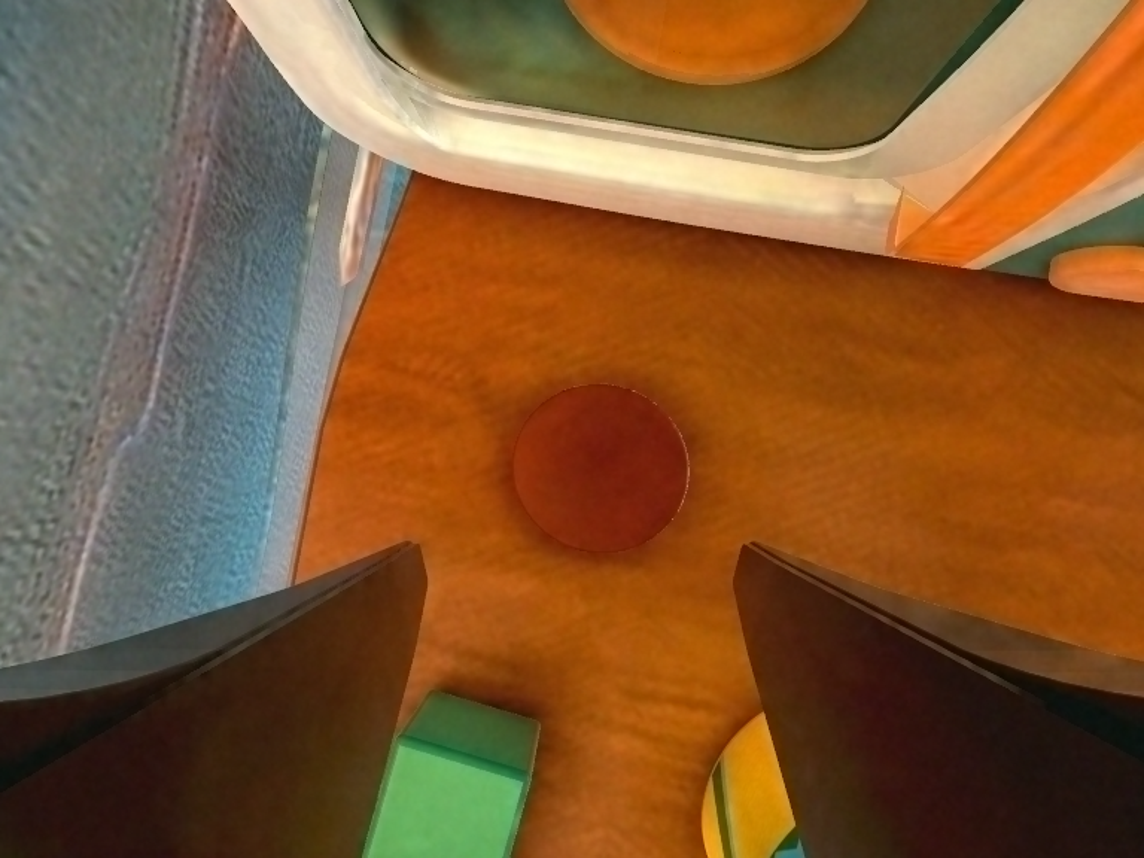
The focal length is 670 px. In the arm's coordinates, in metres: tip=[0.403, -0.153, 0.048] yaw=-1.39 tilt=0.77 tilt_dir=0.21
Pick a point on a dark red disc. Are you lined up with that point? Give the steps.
Dark red disc: pixel (618, 441)
Spot straight below the gripper: (582, 533)
Gap right in the image: about 0.008 m
Gap up in the image: about 0.023 m
Image right, in the arm's axes = (cos(yaw), sin(yaw)) = (cos(-1.39), sin(-1.39)) = (0.180, -0.984)
Image up, in the arm's axes = (-sin(yaw), cos(yaw)) = (0.984, 0.180)
Move = gap right * image right + gap up * image up = 0.008 * (0.180, -0.984) + 0.023 * (0.984, 0.180) = (0.024, -0.004) m
New position = tip + move = (0.403, -0.153) + (0.024, -0.004) = (0.427, -0.157) m
Distance to move = sqrt(0.024^2 + (-0.004)^2) = 0.024 m
Lined up (within 0.02 m)? 0.024 >= 0.02, so no
